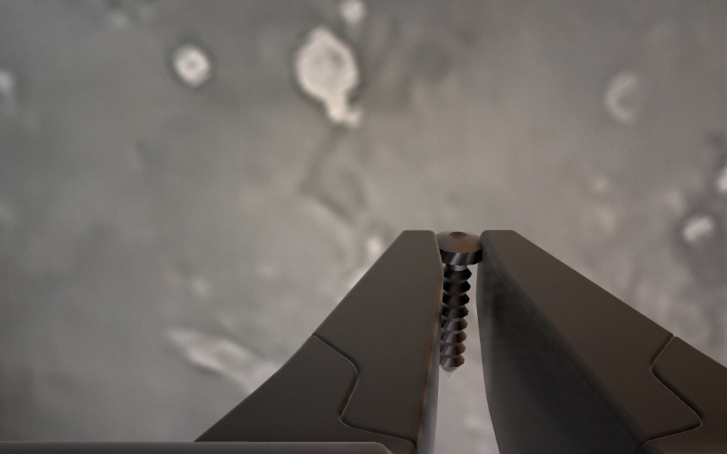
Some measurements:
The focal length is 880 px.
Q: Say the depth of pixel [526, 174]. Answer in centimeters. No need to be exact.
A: Roughly 21 centimeters
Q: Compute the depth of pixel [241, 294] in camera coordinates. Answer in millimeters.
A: Roughly 222 millimeters
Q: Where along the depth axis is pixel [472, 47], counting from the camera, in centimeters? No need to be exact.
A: Roughly 20 centimeters
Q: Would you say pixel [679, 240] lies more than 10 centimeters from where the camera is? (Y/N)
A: Y
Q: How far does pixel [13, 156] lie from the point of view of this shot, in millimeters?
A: Roughly 212 millimeters
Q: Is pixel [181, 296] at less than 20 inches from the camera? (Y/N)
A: Y
